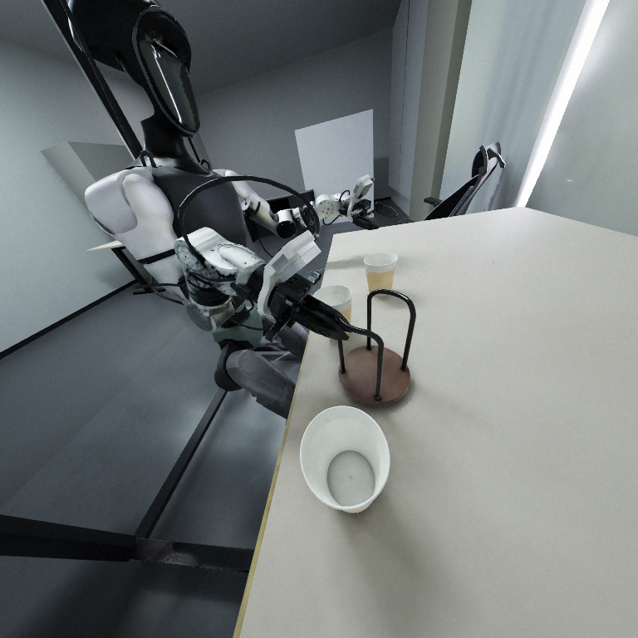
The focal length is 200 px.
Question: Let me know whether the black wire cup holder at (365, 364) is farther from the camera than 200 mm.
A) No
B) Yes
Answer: B)

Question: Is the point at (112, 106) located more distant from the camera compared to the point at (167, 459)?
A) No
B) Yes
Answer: A)

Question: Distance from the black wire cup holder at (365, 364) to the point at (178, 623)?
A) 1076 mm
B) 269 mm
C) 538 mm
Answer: A)

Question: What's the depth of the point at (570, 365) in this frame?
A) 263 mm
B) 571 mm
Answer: A)

